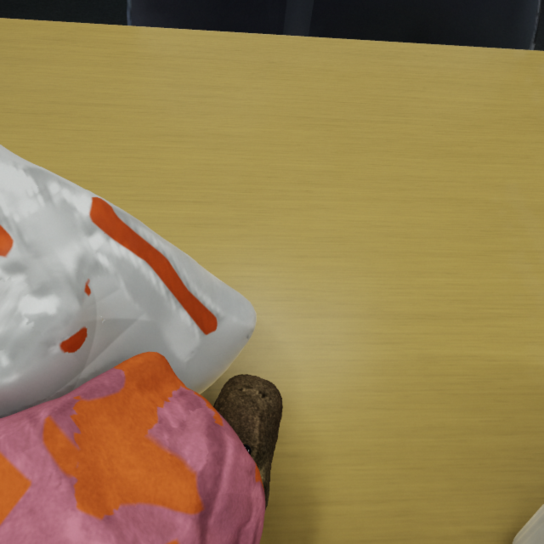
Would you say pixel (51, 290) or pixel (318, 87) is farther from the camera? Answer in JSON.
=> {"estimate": "pixel (318, 87)"}
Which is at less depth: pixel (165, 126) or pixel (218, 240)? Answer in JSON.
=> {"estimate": "pixel (218, 240)"}
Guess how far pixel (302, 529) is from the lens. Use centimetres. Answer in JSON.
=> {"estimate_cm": 33.1}
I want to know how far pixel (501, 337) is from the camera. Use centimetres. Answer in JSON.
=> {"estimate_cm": 43.3}
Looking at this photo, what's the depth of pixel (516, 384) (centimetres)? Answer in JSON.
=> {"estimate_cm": 40.8}
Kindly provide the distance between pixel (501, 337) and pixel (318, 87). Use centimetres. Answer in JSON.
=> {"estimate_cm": 32.2}
